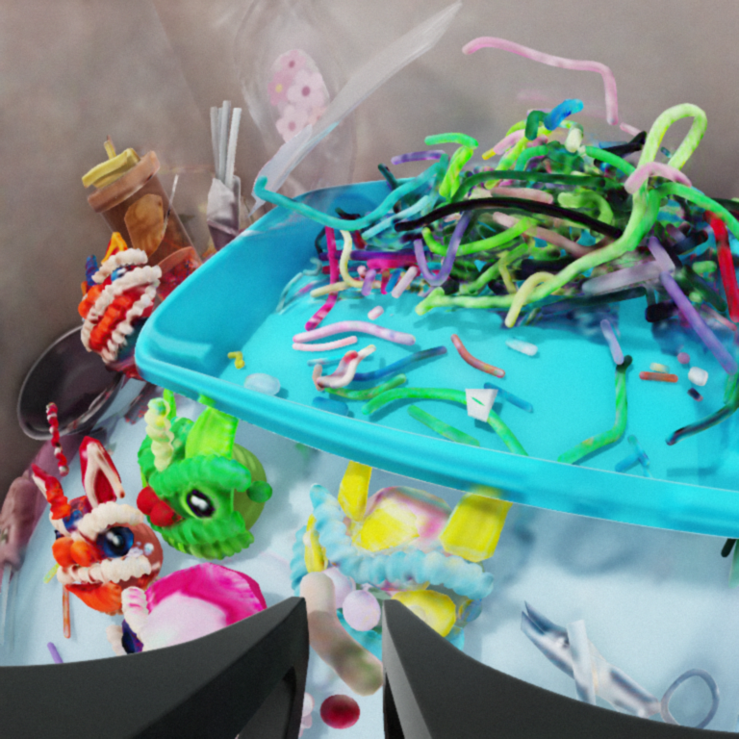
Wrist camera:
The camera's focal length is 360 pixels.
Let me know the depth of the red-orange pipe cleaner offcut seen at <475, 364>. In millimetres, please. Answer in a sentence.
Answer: From where the picture was taken, the red-orange pipe cleaner offcut seen at <475, 364> is about 200 mm away.
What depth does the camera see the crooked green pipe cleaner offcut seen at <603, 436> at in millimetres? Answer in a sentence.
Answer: From the lens, the crooked green pipe cleaner offcut seen at <603, 436> is about 145 mm away.
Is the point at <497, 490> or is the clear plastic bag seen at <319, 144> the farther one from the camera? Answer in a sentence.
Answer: Of the point at <497, 490> and the clear plastic bag seen at <319, 144>, the one farther from the camera is the clear plastic bag seen at <319, 144>.
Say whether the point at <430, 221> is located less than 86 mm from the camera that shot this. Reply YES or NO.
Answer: NO
